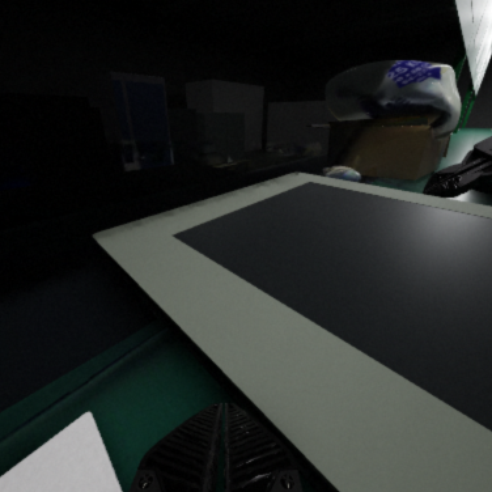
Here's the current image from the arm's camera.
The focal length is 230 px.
Prompt: Which way and how far, horizontally and vertically, to line the fingers up with the surface at column 0, row 416 (centimetres)? Roughly is fine.
Response: 15 cm left, 2 cm down.

Prompt: In your own frame, how far and which ways do you need to move to touch the surface at column 258, row 418 (centimetres)? Roughly is fine.
Response: 2 cm right, 2 cm down, 2 cm forward.

Prompt: I'm the arm. In my wrist camera, how far is the surface at column 335, row 227 above or below where I'm pointing (centimetres)? Roughly is fine.
Response: 11 cm up.

Prompt: Should the hand be moved left or right to match up with the surface at column 335, row 227?
Response: Right.

